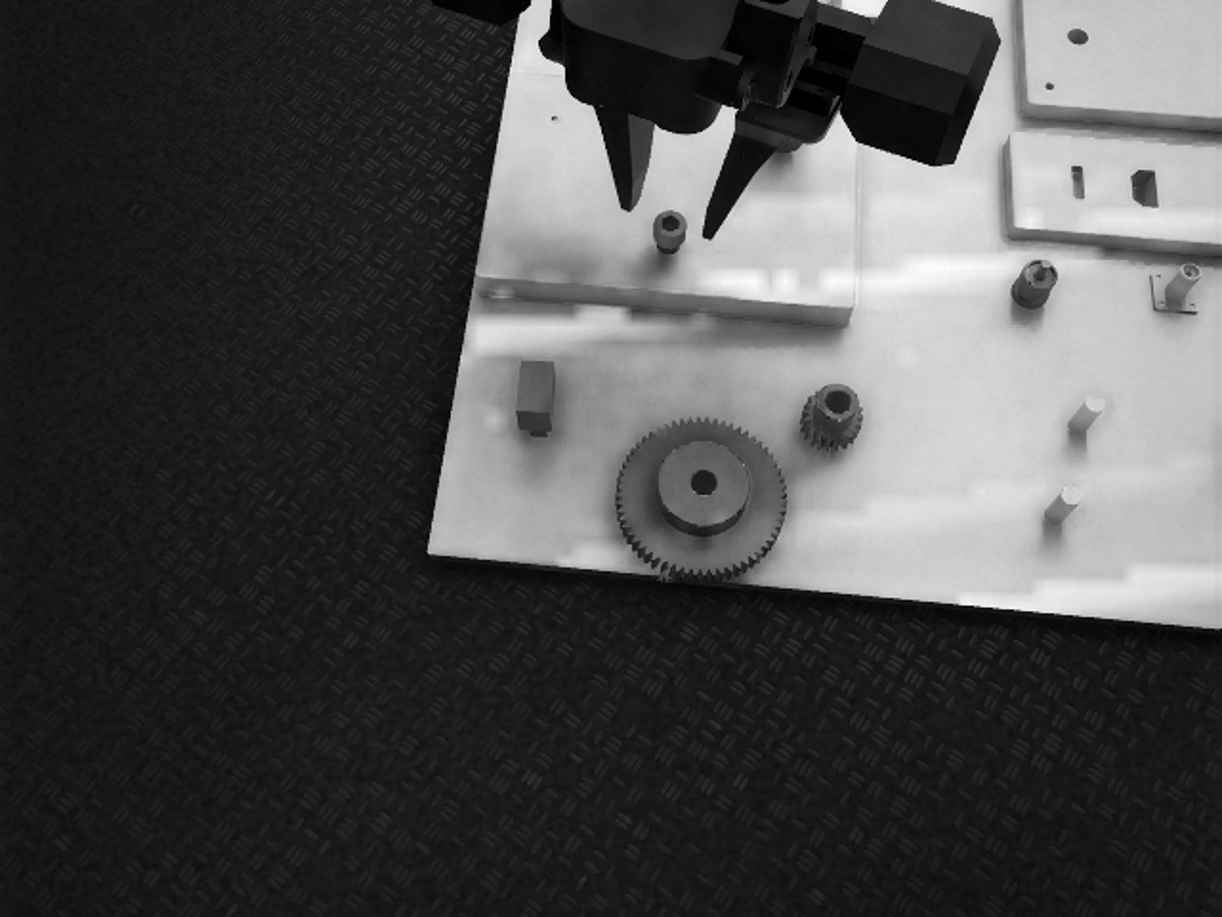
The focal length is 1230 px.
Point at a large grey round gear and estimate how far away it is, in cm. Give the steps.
Pixel: (676, 480)
Endpoints: (614, 500), (786, 500)
Span in the image = 786 - 614 = 172 px
Actual span: about 6.3 cm
Depth = focal length * actual span / span in the image = 1230 * 6.3 / 172 = 45.1 cm
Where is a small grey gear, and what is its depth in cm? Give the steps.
Pixel: (821, 425)
Endpoints: (831, 384), (831, 446)
Span in the image = 446 - 384 = 62 px
Actual span: about 2.3 cm
Depth = focal length * actual span / span in the image = 1230 * 2.3 / 62 = 45.6 cm
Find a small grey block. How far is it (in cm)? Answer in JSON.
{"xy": [541, 396], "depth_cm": 44.8}
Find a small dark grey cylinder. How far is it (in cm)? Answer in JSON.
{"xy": [1037, 274], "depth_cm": 48.2}
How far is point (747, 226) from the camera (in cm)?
49.3
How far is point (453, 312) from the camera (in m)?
0.501
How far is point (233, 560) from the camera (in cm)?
45.6
